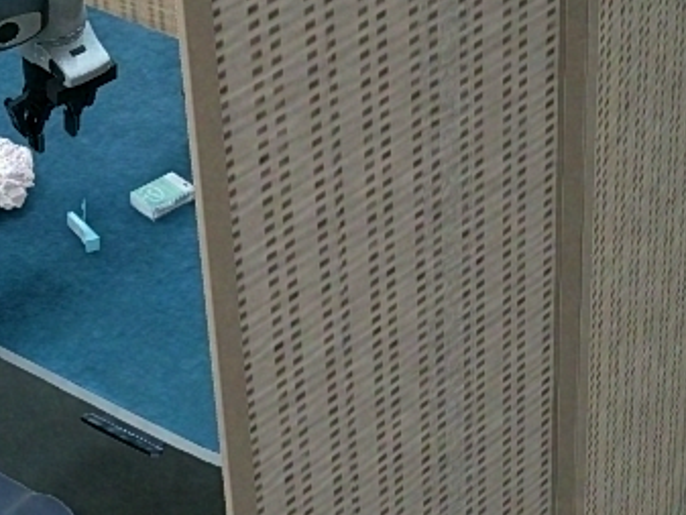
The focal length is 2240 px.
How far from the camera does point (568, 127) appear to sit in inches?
86.80

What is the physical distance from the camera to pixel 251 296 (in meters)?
1.952

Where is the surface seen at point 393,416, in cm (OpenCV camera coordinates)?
(5.0, 15.5, 219.6)

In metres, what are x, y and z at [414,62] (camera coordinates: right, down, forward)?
(0.063, -0.173, 1.991)

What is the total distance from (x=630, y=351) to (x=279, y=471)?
26.57 inches

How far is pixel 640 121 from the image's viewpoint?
2.445m

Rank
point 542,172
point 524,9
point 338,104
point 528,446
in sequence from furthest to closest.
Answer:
point 528,446 → point 542,172 → point 524,9 → point 338,104

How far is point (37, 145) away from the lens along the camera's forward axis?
9.488 ft

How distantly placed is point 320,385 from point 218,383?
0.504 feet

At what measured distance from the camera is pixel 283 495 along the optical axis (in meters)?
2.111

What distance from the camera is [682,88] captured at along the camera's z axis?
101.75 inches

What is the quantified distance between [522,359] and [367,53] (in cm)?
51.2

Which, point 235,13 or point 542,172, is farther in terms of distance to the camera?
point 542,172

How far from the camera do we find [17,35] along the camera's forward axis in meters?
2.669

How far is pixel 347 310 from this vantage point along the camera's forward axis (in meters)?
2.067

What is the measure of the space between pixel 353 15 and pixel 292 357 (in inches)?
12.90

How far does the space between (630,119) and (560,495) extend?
1.397ft

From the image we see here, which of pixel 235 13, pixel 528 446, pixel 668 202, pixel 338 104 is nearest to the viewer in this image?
pixel 235 13

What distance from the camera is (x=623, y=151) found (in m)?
2.411

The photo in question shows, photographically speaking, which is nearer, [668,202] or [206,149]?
[206,149]

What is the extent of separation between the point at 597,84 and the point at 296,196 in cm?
45.1

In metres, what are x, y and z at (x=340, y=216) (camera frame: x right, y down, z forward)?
(-0.002, -0.036, 2.002)
